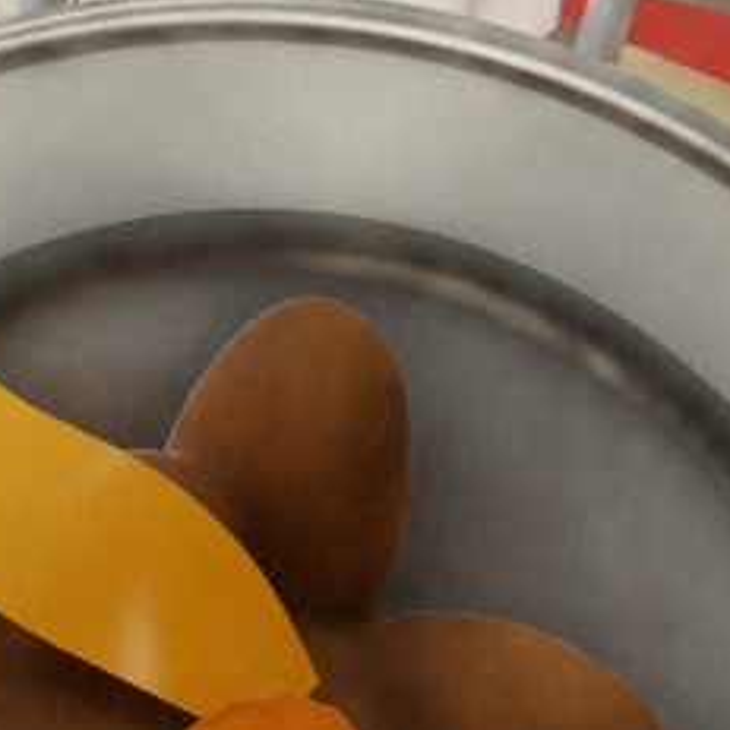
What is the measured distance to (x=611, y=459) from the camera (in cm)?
12.6

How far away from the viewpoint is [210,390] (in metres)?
0.098

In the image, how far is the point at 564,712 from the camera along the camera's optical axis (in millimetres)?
93

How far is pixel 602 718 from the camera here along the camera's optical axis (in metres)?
0.094

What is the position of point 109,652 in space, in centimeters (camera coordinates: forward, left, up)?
(8.7, 1.2, -1.3)

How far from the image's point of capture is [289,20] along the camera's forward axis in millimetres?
102

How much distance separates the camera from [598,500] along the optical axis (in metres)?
0.125

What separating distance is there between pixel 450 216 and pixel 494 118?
15 mm

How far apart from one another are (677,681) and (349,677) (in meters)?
0.034

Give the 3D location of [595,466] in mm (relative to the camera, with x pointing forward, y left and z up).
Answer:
(125, -15, -7)

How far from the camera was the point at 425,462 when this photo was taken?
12.5cm

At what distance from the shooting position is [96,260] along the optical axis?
127mm

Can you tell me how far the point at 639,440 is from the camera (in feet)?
0.413

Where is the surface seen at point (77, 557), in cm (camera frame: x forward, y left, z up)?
(8.8, 1.4, -0.9)

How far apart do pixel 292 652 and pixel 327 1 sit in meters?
0.036
